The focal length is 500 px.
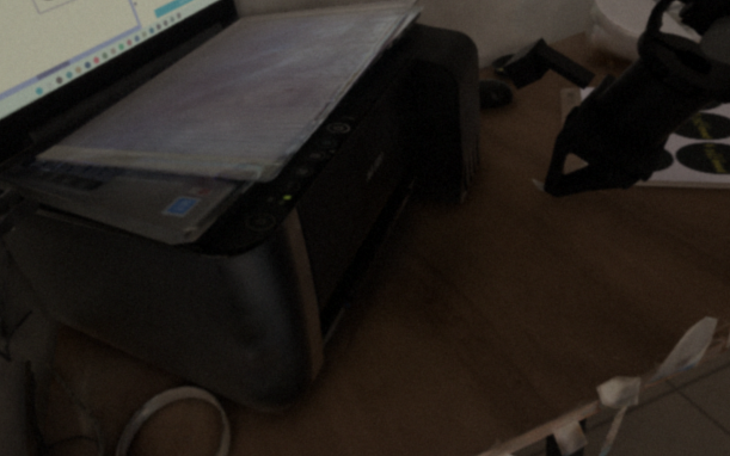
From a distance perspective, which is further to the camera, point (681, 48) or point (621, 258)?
point (621, 258)

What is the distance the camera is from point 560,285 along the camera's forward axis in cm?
47.0

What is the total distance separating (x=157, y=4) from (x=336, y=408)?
1.399ft

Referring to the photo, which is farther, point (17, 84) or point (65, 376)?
point (65, 376)

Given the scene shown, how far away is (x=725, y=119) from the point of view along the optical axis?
622 millimetres

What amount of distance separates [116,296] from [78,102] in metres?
0.192

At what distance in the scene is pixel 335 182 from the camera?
0.354m

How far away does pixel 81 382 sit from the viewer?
0.436 metres

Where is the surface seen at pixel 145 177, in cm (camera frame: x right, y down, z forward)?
(-15.1, -3.4, 31.4)

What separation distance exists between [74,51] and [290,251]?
0.296 m

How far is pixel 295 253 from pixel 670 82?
0.962 feet

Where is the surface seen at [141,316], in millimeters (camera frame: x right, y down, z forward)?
(-177, 69, 375)

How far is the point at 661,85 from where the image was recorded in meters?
0.400

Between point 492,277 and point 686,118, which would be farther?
point 492,277

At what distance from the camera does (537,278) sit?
0.479 meters

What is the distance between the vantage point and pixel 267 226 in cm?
29.0

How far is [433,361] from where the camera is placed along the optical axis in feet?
1.393

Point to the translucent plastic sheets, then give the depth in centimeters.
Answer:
(198, 109), 37.6 centimeters
